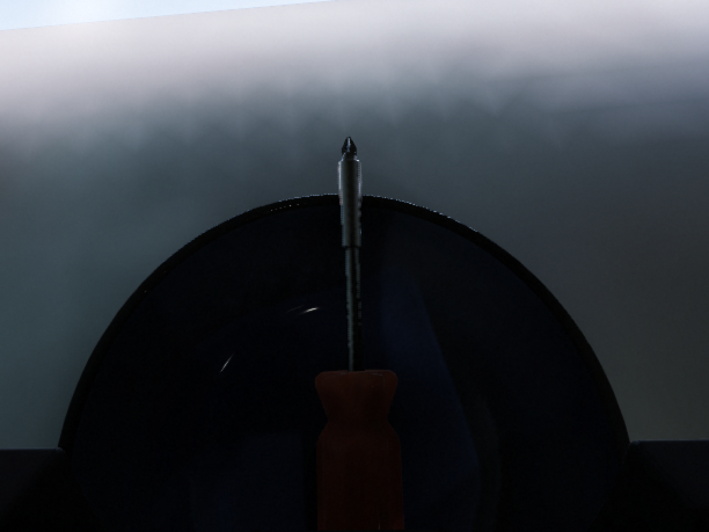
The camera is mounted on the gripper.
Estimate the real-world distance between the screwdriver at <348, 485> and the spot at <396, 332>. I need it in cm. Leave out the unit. 7.8
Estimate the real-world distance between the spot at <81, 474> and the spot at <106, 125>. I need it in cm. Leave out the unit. 21.5
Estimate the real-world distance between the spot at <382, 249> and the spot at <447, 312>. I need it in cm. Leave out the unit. 3.9
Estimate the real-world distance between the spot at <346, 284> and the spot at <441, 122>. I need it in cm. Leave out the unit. 15.9
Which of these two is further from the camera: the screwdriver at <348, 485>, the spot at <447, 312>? spot at <447, 312>
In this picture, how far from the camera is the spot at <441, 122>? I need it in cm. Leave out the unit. 30.3
